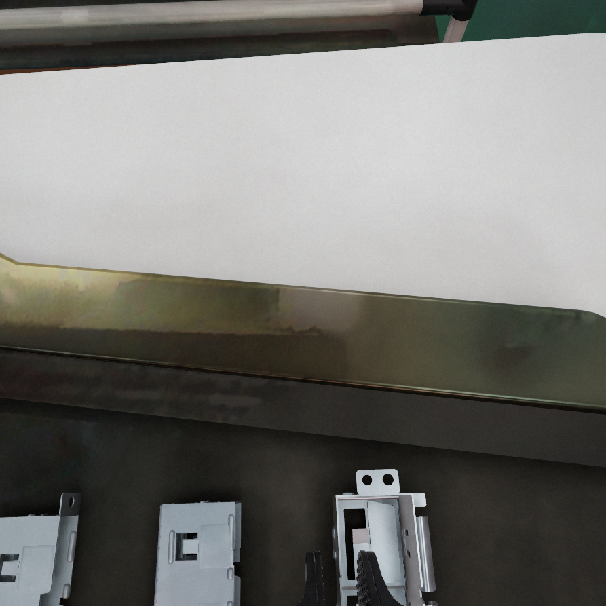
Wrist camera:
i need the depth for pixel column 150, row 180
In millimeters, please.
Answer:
Approximately 289 millimeters.
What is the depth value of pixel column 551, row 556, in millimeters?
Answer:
The camera is 175 millimeters from pixel column 551, row 556.
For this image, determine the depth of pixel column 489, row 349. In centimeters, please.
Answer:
19.7 centimeters, roughly.
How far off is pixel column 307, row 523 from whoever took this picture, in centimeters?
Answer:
I'd say 18.1 centimeters.
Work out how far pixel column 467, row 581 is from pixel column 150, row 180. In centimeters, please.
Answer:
Estimated: 26.1 centimeters.
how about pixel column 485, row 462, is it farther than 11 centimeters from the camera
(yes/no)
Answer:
yes
